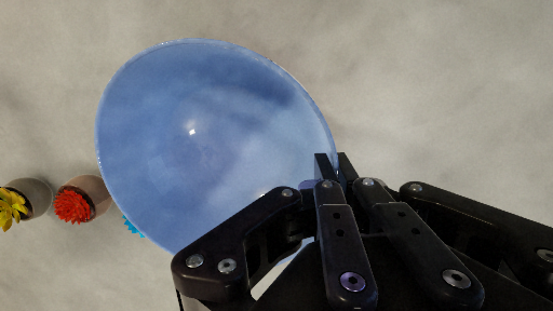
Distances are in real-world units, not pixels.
**Question:** how far the point at (197, 291) from the point at (218, 296)
**Answer:** 0.7 centimeters

**Question:** Tell me the distance from the viewpoint to the point at (185, 176).
**Answer:** 23.3 centimeters

**Question:** Depth of the point at (14, 167) from the viewer?
**Answer:** 41.2 centimeters

